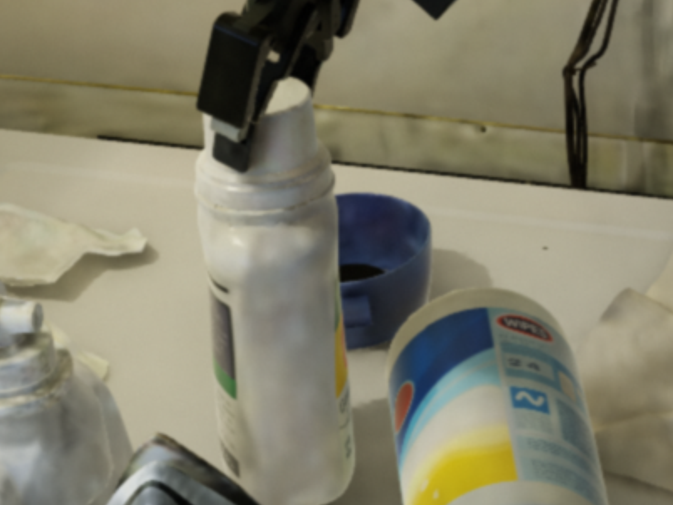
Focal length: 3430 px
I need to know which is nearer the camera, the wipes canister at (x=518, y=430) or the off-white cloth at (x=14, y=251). the wipes canister
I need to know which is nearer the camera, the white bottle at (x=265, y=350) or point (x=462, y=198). the white bottle at (x=265, y=350)
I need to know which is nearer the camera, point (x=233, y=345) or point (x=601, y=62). point (x=233, y=345)
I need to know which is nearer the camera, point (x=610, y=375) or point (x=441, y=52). point (x=610, y=375)
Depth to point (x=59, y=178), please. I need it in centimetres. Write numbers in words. two hundred twenty-eight centimetres
